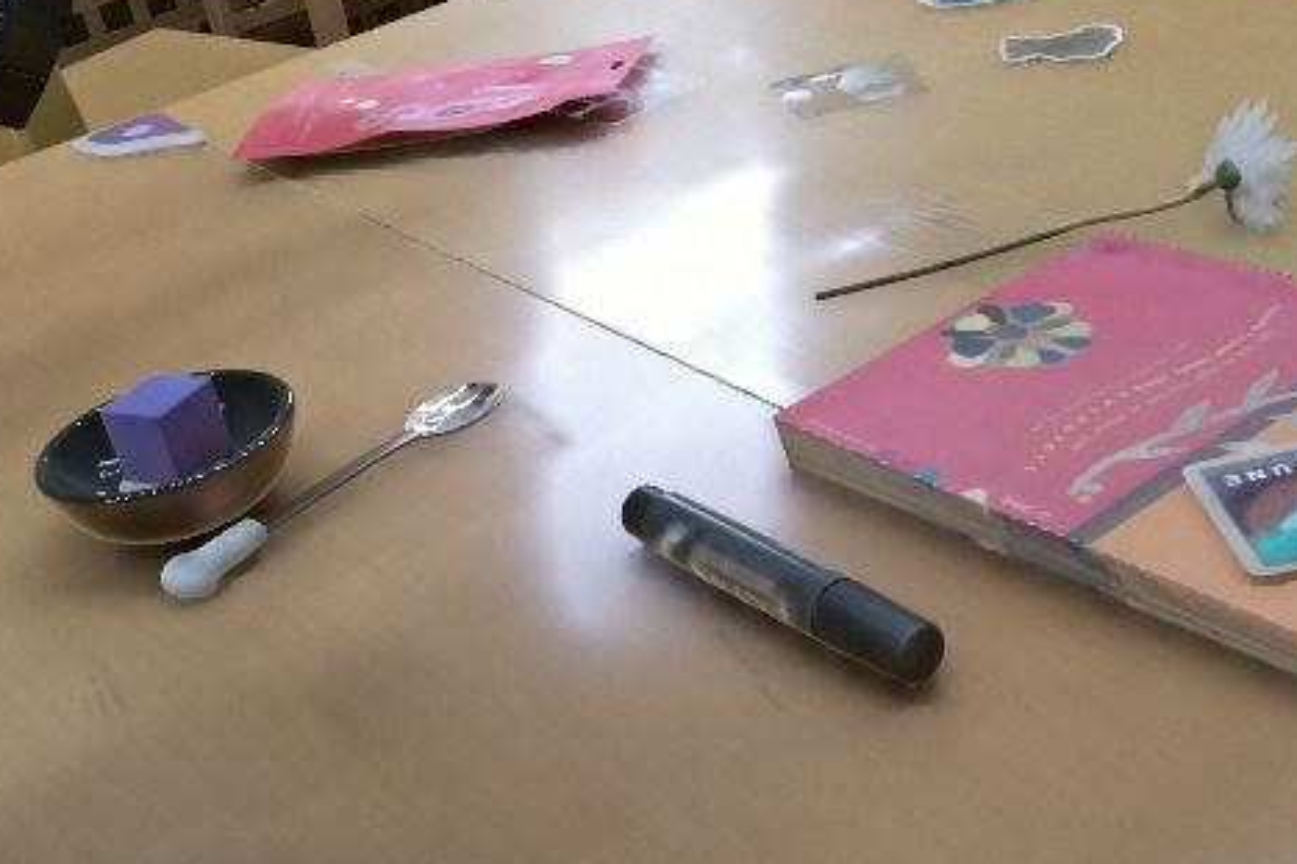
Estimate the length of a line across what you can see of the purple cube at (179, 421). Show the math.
Actual span ≈ 3.9 cm
Endpoints: (112, 444), (220, 408)
Apparent span = √((220 - 112)² + (444 - 408)²) = 114 px
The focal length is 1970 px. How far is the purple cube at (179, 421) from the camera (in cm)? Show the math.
Depth = focal length × actual span / apparent span = 1970 × 3.9 / 114 = 67.4 cm
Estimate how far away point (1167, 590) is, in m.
0.53
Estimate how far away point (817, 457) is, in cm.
63.2
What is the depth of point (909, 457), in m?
0.60
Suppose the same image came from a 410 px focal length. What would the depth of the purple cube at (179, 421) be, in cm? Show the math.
Depth = focal length × actual span / apparent span = 410 × 3.9 / 114 = 14.0 cm
